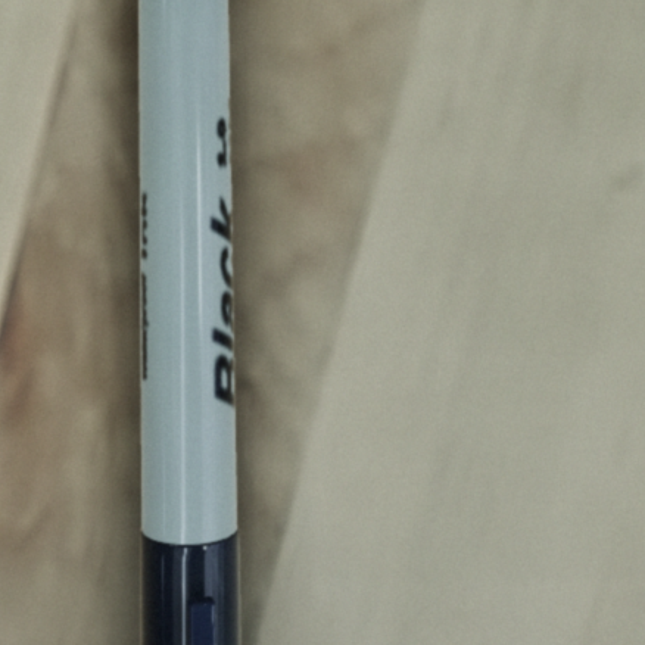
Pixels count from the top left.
Estimate the camera's range to the grey pen at 181,124. (Unit: metres) Reply in plain English.

0.141 meters.

Give the depth of point 196,474 relative to the camera. (Unit: metres) Reply in plain English.

Maybe 0.148 meters.

Please report the distance between the lens and point 12,251. (Unit: metres) Reply in plain English.

Estimated at 0.154 meters.

How far is it from the grey pen at 181,124 over to point 2,443? (Unit: metres) Reply in plain English.

My estimate is 0.049 meters.

